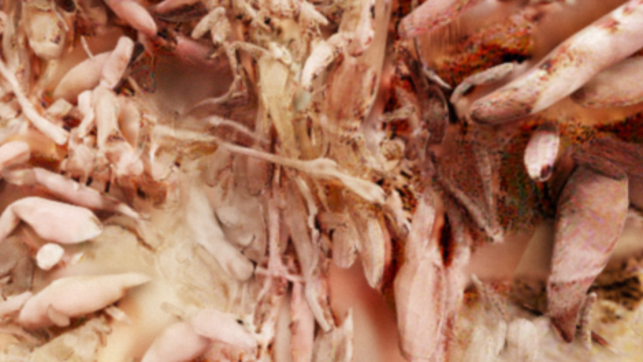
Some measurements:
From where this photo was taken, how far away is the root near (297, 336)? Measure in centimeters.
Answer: 23.1
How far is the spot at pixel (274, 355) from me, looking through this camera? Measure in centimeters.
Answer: 24.5
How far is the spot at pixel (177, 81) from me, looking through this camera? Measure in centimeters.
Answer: 28.1
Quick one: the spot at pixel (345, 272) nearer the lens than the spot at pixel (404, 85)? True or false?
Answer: False
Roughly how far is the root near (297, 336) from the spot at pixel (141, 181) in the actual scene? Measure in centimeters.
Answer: 14.7
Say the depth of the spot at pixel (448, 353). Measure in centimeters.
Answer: 22.5
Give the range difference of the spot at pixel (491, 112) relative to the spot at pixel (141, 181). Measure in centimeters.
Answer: -11.1
